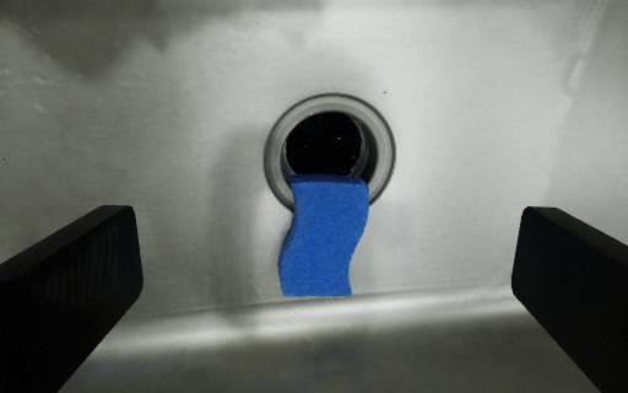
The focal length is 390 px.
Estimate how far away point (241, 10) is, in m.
0.287
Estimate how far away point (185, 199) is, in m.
0.345
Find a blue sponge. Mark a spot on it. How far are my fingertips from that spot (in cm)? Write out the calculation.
Where the fingertips would meet: at (323, 225), depth ≈ 10.3 cm
Blue sponge: at (319, 260), depth ≈ 35.4 cm
Forward = object depth - fingertip depth = 35.4 - 10.3 = 25.1 cm
Right of the fingertips ≈ 0.2 cm
Down from the fingertips ≈ 5.1 cm
Distance = √(forward² + right² + down²) = √(25.1² + 0.2² + 5.1²) = 25.6 cm
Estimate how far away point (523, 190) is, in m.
0.376
